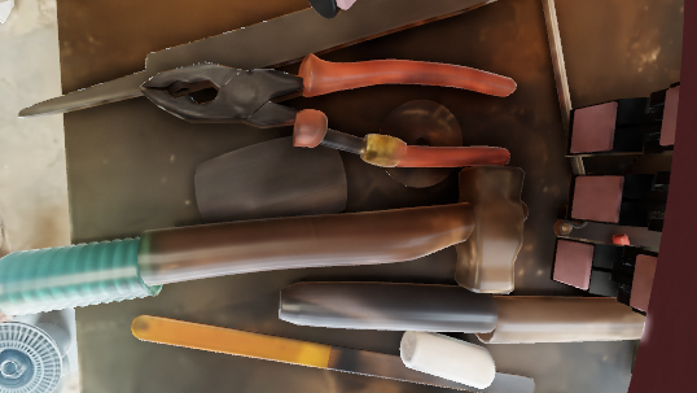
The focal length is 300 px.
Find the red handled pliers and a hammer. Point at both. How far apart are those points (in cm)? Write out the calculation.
Red handled pliers: pixel (235, 88), depth ≈ 16.1 cm
Hammer: pixel (413, 235), depth ≈ 16.2 cm
Difference in the image plane ≈ 12.4 cm
Depth difference = 16.2 - 16.1 = 0.1 cm
Distance = √(difference in the image plane² + depth difference²) = √(12.4² + 0.1²) = 12.4 cm
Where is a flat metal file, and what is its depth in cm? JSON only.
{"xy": [286, 46], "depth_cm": 17.0}
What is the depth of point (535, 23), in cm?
18.6
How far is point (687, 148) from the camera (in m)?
0.012
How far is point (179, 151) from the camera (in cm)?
17.9
